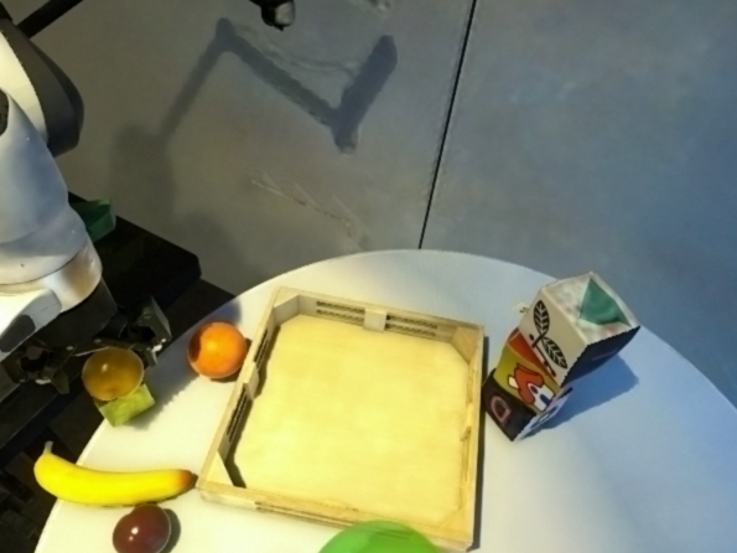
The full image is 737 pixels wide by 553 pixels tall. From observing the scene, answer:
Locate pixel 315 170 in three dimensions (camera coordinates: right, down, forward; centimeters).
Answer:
(-14.1, -28.3, 138.3)

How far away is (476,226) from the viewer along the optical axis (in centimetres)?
124.3

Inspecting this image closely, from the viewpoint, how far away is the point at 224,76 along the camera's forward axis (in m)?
1.308

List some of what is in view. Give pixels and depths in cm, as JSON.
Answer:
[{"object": "yellow fruit", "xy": [103, 375], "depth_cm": 57.8}, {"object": "orange fruit", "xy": [216, 358], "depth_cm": 64.8}, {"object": "yellow banana", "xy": [113, 491], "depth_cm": 56.6}, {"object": "patterned toy block", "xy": [517, 355], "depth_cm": 57.3}, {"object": "dark red fruit", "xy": [139, 541], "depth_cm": 52.9}, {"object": "wooden tray", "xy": [351, 417], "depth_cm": 67.0}]

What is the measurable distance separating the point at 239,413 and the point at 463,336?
310 mm

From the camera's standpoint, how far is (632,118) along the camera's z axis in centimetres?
89.8

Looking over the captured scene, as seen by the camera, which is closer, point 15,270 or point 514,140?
point 15,270

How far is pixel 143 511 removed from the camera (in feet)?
1.793

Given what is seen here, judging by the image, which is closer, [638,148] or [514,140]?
[638,148]

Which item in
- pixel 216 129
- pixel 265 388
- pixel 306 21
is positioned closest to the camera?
pixel 265 388

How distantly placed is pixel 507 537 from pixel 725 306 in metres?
0.791

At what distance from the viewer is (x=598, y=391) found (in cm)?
72.5

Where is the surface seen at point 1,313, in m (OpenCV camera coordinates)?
(-0.282, 0.028, 0.411)

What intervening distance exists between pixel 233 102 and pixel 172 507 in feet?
3.450

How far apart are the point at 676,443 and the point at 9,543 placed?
1721 mm

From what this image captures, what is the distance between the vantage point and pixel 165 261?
87.1cm

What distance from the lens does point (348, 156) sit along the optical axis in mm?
1291

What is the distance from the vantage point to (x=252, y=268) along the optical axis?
1.890m
